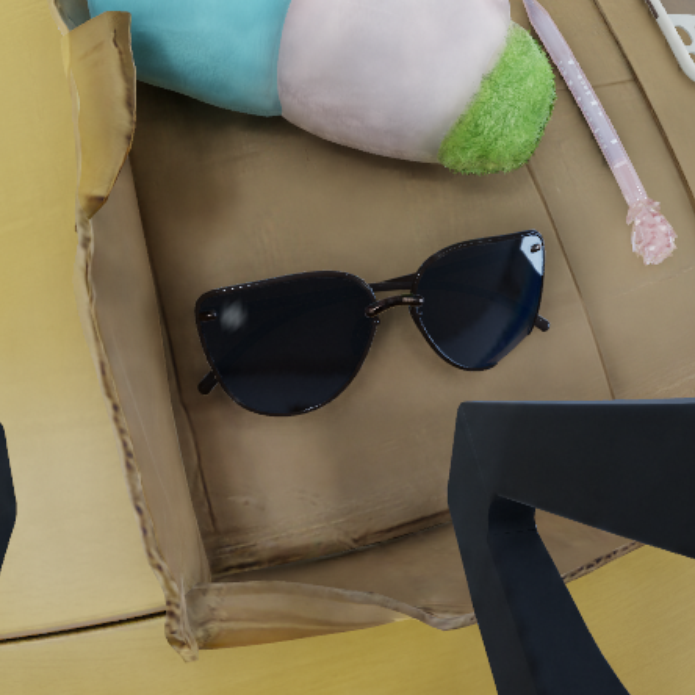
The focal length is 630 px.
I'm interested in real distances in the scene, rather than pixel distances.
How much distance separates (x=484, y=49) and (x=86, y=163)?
13.6cm

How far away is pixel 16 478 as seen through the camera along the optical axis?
228 millimetres

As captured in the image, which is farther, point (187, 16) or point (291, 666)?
point (291, 666)

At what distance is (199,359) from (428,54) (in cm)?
14.1

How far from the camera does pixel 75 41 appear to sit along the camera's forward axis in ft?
0.583

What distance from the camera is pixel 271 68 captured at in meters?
0.206

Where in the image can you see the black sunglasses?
(470,288)

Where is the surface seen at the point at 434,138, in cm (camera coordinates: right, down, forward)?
(3.3, -7.4, 21.7)

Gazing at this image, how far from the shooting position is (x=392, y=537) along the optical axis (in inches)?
9.33

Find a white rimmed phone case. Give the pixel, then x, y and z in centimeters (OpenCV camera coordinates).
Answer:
(686, 5), at (21.8, -20.1, 31.3)

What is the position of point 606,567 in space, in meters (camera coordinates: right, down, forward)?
(0.117, 0.098, 0.255)

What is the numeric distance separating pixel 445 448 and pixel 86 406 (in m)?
0.144

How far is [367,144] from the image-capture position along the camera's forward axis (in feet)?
0.759

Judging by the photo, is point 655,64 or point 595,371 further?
point 655,64

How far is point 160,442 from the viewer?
0.649ft

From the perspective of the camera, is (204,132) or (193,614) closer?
(193,614)

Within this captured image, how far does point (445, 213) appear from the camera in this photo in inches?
10.36

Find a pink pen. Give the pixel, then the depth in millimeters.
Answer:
(647, 237), 263 millimeters

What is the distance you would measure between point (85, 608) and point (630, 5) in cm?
41.3

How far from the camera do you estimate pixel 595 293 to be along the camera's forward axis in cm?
27.1
